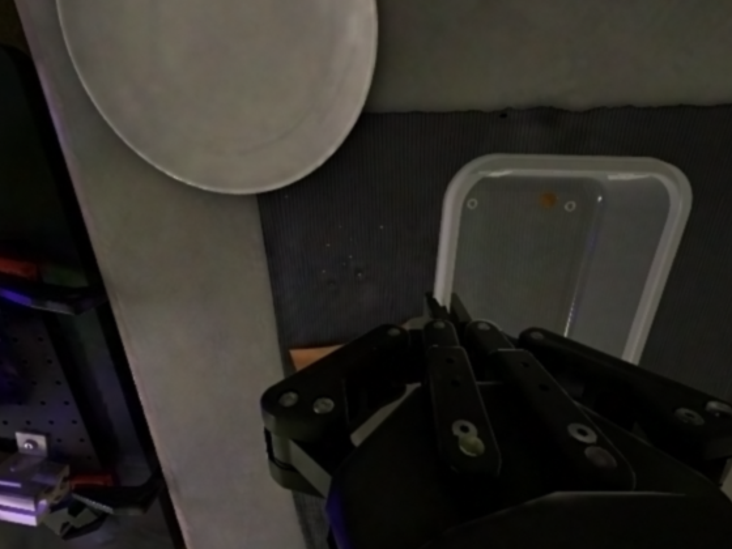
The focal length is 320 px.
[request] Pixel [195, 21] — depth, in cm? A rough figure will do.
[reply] 21 cm.
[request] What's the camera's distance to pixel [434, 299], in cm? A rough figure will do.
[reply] 15 cm.
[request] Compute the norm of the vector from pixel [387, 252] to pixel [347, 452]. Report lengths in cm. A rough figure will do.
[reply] 20 cm.
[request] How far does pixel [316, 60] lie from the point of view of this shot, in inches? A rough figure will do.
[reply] 9 in.
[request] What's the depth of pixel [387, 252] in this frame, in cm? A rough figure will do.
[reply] 26 cm.
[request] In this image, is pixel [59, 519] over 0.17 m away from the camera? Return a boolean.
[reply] True
